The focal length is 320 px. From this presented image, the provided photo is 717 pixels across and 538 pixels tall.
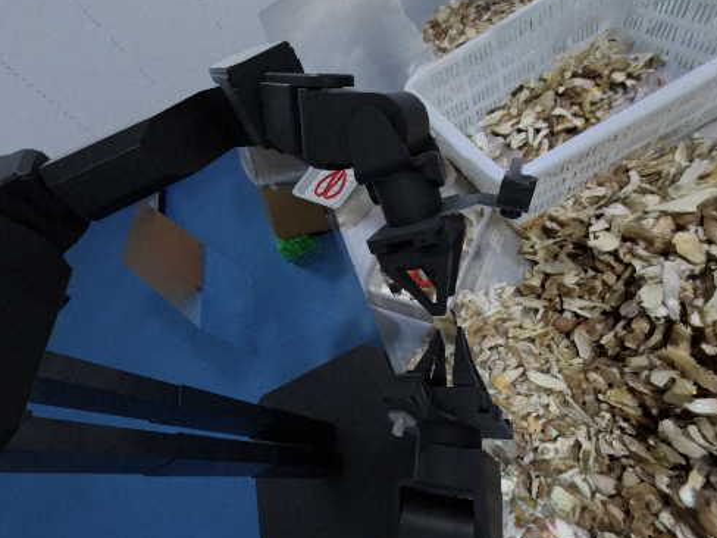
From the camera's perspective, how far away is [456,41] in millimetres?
1001

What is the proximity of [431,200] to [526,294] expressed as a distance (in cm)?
35.9

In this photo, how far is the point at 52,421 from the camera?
0.45 meters

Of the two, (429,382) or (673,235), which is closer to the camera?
(429,382)

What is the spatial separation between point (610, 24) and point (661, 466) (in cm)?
89.7

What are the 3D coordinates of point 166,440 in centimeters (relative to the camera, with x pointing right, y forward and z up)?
(-33.0, 57.5, -30.0)

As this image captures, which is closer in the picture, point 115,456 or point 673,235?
point 673,235

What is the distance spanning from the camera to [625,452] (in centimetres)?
36.9

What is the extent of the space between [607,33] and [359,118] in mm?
799

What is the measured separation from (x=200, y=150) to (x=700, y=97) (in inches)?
31.05

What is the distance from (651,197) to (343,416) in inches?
41.15

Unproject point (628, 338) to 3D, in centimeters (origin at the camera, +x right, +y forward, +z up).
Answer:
(34.7, 39.6, -9.1)

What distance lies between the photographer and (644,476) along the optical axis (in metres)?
0.34

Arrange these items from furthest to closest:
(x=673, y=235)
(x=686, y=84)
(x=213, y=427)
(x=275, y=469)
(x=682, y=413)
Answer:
(x=275, y=469), (x=213, y=427), (x=686, y=84), (x=673, y=235), (x=682, y=413)

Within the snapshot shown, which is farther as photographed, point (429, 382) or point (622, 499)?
point (622, 499)

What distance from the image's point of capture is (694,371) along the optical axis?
315 mm

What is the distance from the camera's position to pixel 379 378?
1.15 m

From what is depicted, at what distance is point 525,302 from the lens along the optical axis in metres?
0.54

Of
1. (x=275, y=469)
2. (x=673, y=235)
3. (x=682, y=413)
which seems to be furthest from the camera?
(x=275, y=469)

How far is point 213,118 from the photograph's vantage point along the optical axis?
507mm

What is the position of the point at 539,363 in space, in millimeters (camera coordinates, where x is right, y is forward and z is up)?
(278, 476, -146)

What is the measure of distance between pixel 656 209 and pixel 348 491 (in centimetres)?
106.7

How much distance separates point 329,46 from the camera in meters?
1.49
